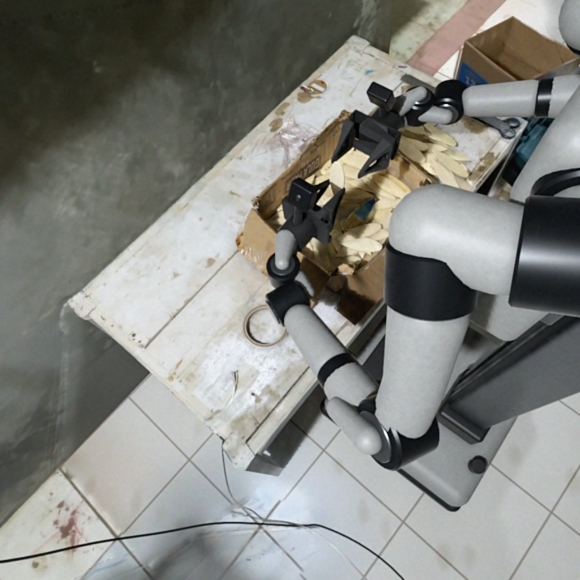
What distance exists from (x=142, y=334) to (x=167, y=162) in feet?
1.31

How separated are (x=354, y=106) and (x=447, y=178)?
33.6cm

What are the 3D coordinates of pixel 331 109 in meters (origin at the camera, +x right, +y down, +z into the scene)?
(0.111, -0.487, 1.237)

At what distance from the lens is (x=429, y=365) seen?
0.45 metres

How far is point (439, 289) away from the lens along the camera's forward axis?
1.306ft

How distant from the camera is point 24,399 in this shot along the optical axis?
1.16 meters

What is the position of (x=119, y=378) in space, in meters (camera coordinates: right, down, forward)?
(-0.545, 0.282, 1.468)

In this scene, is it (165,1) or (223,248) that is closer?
(165,1)

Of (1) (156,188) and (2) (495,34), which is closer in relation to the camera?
(1) (156,188)

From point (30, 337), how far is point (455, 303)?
3.258 feet

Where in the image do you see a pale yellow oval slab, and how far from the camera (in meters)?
[397, 192], 1.087 meters

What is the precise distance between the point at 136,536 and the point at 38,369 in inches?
19.08

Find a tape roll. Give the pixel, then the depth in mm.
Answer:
(259, 309), 1006 mm

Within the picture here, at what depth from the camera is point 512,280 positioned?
0.36 meters

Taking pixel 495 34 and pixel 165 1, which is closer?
pixel 165 1

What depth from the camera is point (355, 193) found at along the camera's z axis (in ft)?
3.61

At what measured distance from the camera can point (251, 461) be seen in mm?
912

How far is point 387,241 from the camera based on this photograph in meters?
0.44

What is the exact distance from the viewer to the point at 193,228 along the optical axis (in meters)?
1.11
